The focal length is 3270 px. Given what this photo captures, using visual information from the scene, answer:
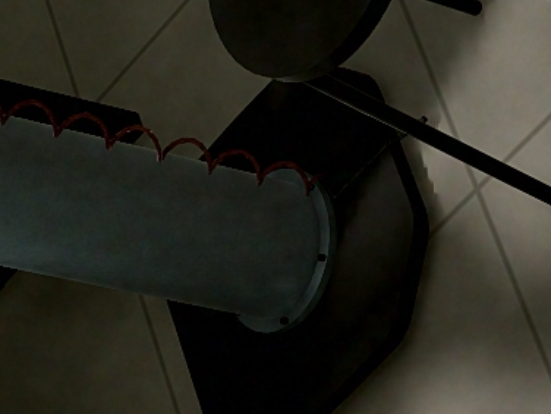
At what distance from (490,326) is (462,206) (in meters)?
0.16

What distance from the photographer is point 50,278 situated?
4610 millimetres

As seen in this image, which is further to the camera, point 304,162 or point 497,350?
point 304,162

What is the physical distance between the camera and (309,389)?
4068mm

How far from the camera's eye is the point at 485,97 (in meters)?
3.97

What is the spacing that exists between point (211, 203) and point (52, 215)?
0.24 meters

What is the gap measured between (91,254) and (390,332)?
0.38m

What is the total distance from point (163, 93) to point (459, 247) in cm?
67.7

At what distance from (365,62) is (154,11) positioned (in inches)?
18.79

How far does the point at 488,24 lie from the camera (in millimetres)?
3985

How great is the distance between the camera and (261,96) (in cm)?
425.0

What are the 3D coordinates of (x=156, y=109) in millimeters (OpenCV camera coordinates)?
(-164, -134, 4487)

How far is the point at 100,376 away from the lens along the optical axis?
176.25 inches

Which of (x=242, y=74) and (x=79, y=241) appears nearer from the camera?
(x=79, y=241)

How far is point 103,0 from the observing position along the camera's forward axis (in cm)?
463.1

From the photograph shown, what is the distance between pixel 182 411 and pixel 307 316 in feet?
1.01

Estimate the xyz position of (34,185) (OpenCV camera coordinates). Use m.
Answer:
(-0.281, -0.025, 3.814)

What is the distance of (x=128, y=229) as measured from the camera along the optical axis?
153.64 inches

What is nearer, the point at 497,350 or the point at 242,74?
the point at 497,350

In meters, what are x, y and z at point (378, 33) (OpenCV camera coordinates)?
(0.131, -0.220, 4.145)

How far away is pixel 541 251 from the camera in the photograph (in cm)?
384.2
